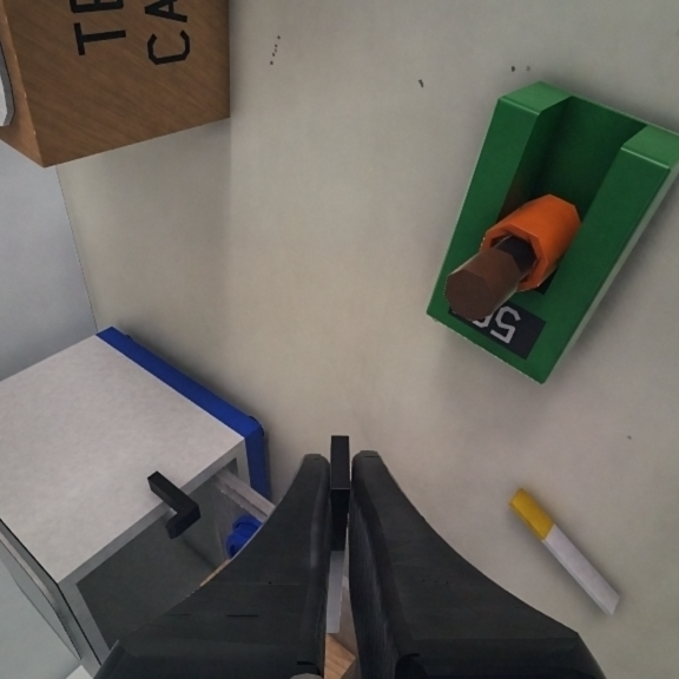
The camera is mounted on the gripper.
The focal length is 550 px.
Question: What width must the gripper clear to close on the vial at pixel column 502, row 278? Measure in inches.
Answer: about 0.6 in

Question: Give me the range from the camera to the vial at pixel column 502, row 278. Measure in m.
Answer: about 0.163 m

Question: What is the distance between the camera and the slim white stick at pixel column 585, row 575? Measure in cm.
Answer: about 27.9 cm

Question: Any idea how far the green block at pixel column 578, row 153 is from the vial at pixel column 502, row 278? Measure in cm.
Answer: about 6.4 cm

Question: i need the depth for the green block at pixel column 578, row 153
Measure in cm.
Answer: about 19.1 cm

